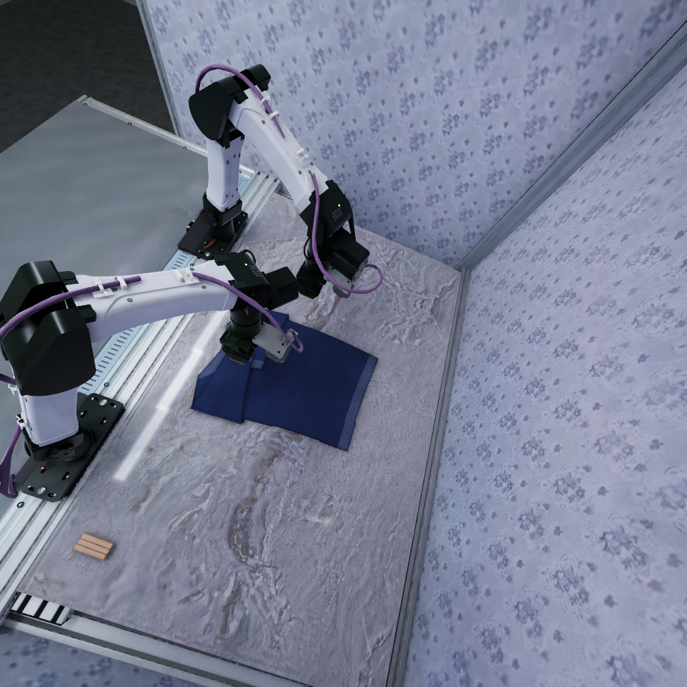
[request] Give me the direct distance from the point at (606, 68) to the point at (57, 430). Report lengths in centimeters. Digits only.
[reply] 115.6
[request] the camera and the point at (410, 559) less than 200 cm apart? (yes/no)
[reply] yes
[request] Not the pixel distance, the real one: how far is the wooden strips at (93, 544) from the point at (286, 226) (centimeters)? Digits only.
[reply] 89.1
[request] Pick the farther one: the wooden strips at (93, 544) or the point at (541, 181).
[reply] point at (541, 181)
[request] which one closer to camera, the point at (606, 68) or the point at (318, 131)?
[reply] point at (606, 68)
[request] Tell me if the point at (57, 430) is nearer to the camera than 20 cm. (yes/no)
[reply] no
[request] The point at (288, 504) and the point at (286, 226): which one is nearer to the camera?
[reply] point at (288, 504)
